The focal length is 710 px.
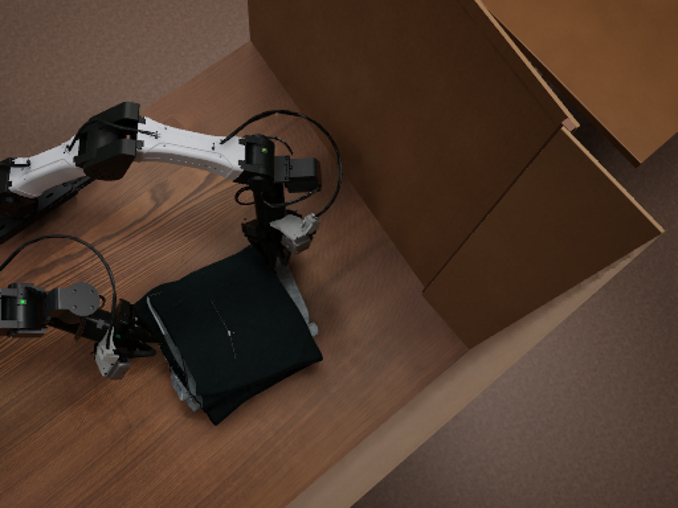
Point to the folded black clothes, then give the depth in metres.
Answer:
(239, 356), 1.311 metres

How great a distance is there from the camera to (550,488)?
2.08 metres

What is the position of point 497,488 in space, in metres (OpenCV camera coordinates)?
(0.463, 0.688, 2.067)

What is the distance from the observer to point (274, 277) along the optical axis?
137.2cm

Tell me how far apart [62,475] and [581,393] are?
5.013ft

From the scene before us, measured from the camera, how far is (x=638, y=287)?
7.492 ft

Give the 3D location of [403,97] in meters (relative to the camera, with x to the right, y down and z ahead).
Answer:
(0.096, -0.234, 1.055)

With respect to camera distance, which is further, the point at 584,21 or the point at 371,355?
the point at 584,21

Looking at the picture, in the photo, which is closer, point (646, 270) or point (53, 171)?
point (53, 171)

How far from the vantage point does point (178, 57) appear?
2.39 m

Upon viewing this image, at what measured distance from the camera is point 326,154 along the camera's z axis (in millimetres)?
1521

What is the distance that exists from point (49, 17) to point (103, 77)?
0.970 ft

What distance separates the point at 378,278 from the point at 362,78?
1.483 feet

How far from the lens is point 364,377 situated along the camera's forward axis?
1.39 metres

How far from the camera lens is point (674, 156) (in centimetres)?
243.2

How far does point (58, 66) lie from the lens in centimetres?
234.0

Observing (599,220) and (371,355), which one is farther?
(371,355)

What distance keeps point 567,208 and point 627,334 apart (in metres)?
1.59
